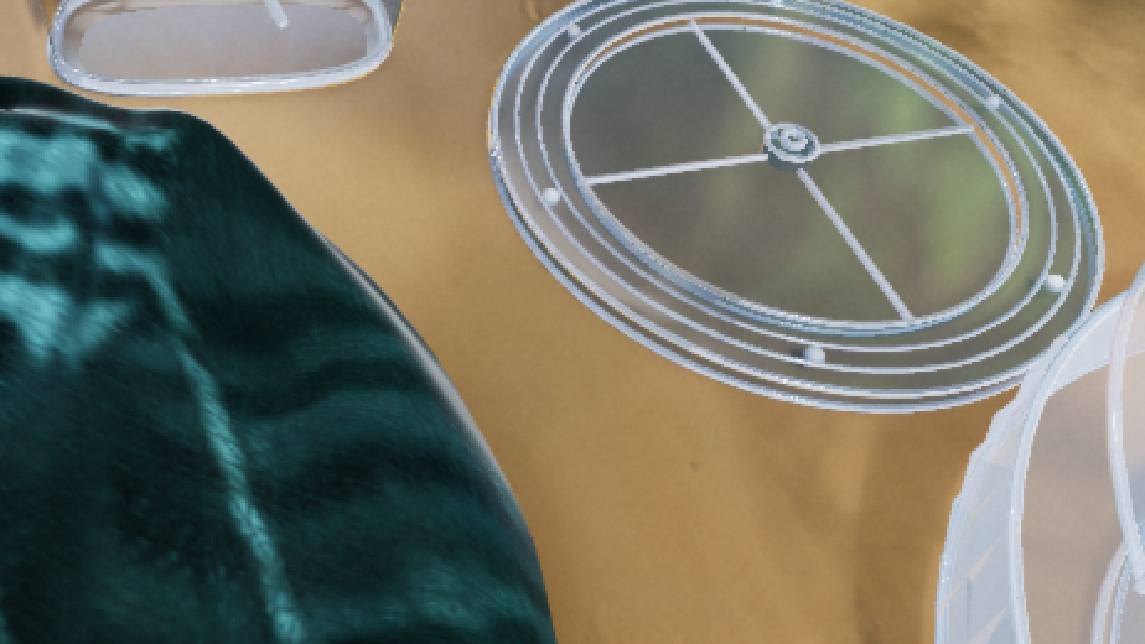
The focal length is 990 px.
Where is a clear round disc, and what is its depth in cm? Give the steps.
Position in the image: (705, 196)
Edges: (493, 96), (1097, 297)
Size in the image = √((1097 − 493)² + (297 − 96)²) = 637 px
Real size ≈ 16.0 cm
Distance = focal length × real size / size in the image = 990 × 16.0 / 637 = 24.9 cm
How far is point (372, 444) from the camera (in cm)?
15.8
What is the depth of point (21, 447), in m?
0.147
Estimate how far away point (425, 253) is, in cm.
23.9
